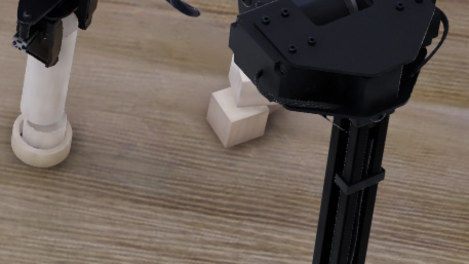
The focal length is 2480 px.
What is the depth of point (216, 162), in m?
1.718
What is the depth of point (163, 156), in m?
1.718
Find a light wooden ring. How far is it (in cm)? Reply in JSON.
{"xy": [53, 154], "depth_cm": 169.5}
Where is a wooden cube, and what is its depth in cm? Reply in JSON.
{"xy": [243, 121], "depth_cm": 171.1}
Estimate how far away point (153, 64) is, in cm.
177.4
